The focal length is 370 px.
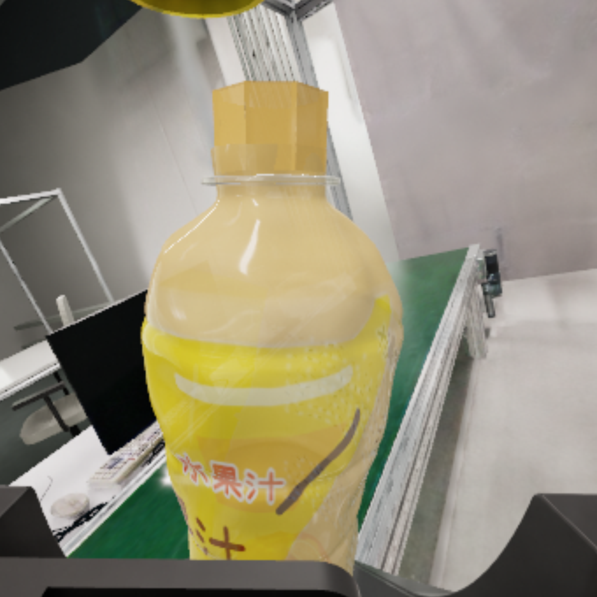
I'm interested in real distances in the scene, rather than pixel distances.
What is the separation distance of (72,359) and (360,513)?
0.709 meters

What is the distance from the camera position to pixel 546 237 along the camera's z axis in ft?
3.604

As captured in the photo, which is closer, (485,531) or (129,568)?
(129,568)

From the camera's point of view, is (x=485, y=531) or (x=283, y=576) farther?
(x=485, y=531)

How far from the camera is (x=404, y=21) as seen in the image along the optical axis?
107.3 cm

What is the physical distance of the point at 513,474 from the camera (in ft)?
1.647

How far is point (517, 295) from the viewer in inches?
41.18

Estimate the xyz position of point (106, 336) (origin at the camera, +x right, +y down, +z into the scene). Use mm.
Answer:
(-438, 93, 799)

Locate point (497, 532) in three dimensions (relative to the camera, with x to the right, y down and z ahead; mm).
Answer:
(232, 282, 430)

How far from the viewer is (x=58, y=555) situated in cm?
4.8

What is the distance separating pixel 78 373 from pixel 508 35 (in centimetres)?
128.0

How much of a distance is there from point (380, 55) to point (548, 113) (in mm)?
459

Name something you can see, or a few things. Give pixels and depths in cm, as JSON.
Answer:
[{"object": "bottle", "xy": [239, 311], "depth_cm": 6.7}]

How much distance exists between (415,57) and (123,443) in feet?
4.108

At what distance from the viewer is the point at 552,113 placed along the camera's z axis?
3.310 feet

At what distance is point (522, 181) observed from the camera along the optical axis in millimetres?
1082

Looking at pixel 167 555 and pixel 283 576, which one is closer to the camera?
pixel 283 576

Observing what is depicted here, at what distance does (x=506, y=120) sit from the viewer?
1054 millimetres
